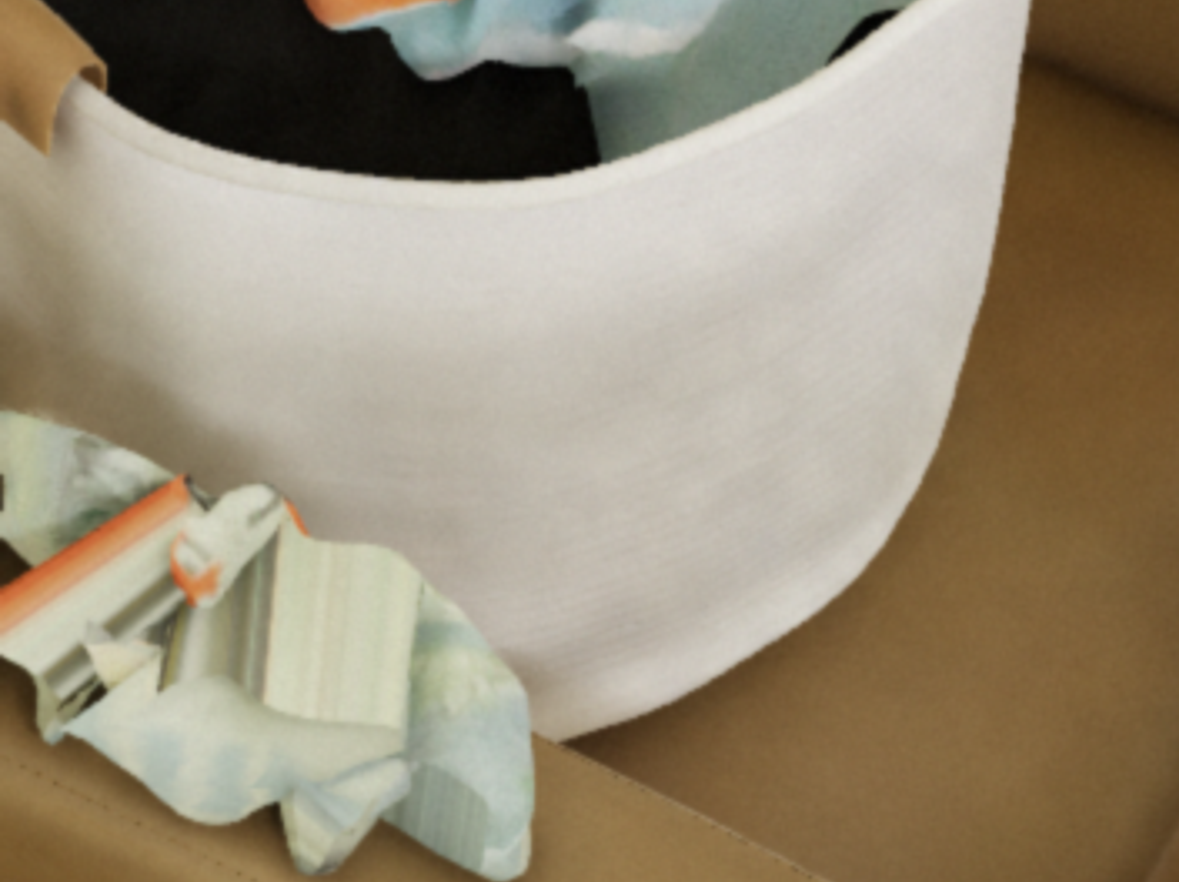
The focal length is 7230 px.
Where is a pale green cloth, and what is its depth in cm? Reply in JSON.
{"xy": [195, 626], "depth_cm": 211.0}
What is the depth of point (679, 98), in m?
2.315
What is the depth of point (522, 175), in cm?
228.3
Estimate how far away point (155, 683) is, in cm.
210.3
